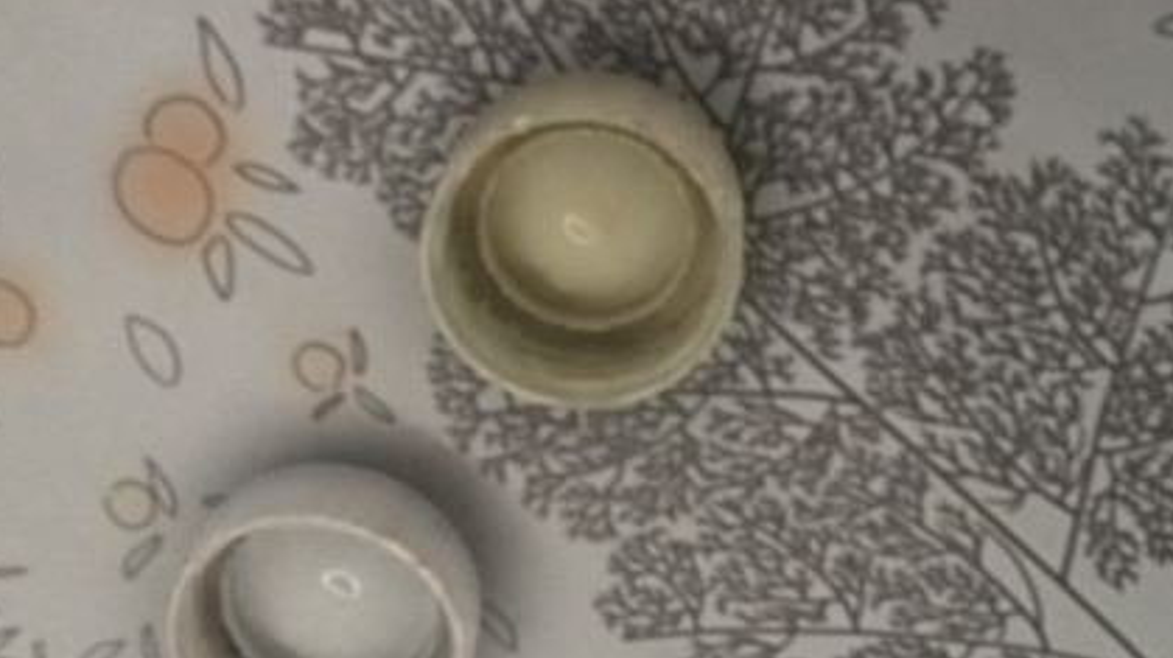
How wide must the gripper open to fit around the cream bottle cap at x=516, y=245?
=> 30 mm
What distance separates the white bottle cap at x=331, y=606 from the camera?
=> 242 mm
